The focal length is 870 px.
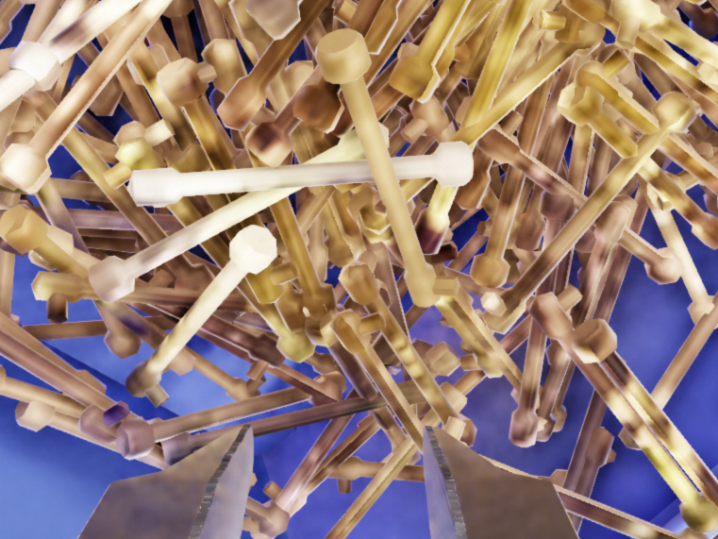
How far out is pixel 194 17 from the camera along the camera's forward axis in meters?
0.275

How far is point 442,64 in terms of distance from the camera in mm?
216

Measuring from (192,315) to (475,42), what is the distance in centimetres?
10.7

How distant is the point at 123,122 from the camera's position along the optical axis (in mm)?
285

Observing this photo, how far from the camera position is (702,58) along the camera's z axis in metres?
0.229

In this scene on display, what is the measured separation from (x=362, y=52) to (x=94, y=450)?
0.588ft

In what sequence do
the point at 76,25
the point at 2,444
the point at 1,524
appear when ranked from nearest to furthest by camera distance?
the point at 76,25, the point at 1,524, the point at 2,444

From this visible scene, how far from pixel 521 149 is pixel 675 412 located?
0.332 ft

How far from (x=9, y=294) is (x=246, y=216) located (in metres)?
0.080

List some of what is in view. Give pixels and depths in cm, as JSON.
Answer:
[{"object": "brown knobbed rod", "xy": [336, 59], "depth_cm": 18.2}]

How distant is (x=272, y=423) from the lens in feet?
0.863

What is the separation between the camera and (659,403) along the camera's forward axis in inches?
10.48

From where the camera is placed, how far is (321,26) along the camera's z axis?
0.729ft

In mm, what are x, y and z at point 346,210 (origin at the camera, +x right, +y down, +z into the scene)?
(-3, -16, 245)

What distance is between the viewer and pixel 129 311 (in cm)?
24.7

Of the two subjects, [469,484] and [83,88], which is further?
[83,88]

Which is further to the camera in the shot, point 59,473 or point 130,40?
point 59,473

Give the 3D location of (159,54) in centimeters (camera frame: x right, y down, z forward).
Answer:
(-5.2, -5.7, 23.0)
